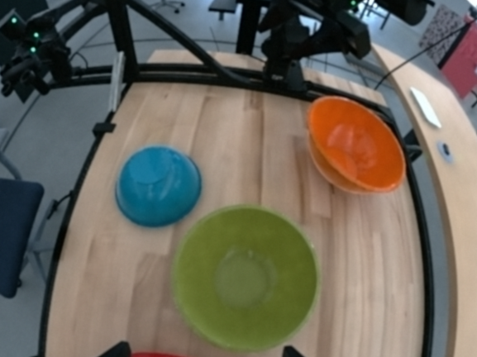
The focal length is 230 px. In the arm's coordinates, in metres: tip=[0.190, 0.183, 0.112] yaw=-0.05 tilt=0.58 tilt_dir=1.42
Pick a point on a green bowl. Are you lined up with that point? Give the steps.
Green bowl: pixel (230, 280)
Going straight down, the gripper lands at: (205, 323)
Offset right in the image: about 0.036 m
Offset up in the image: about 0.061 m
Image right, in the arm's axes = (cos(yaw), sin(yaw)) = (cos(-0.05), sin(-0.05)) = (0.999, -0.050)
Image up, in the arm's axes = (-sin(yaw), cos(yaw)) = (0.050, 0.999)
Move = offset right * image right + offset up * image up = 0.036 * (0.999, -0.050) + 0.061 * (0.050, 0.999) = (0.039, 0.059) m
Target = tip + move = (0.190, 0.183) + (0.039, 0.059) = (0.229, 0.242) m
Distance to move = sqrt(0.039^2 + 0.059^2) = 0.071 m
Lined up (within 0.02 m)? 0.071 >= 0.02, so no
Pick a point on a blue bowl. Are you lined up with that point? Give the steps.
Blue bowl: pixel (163, 181)
Going straight down, the gripper lands at: (205, 323)
Offset right in the image: about -0.065 m
Offset up in the image: about 0.193 m
Image right, in the arm's axes = (cos(yaw), sin(yaw)) = (cos(-0.05), sin(-0.05)) = (0.999, -0.050)
Image up, in the arm's axes = (-sin(yaw), cos(yaw)) = (0.050, 0.999)
Move = offset right * image right + offset up * image up = -0.065 * (0.999, -0.050) + 0.193 * (0.050, 0.999) = (-0.055, 0.196) m
Target = tip + move = (0.190, 0.183) + (-0.055, 0.196) = (0.135, 0.379) m
Distance to move = sqrt((-0.055)^2 + 0.196^2) = 0.204 m
Lined up (within 0.02 m)? 0.204 >= 0.02, so no
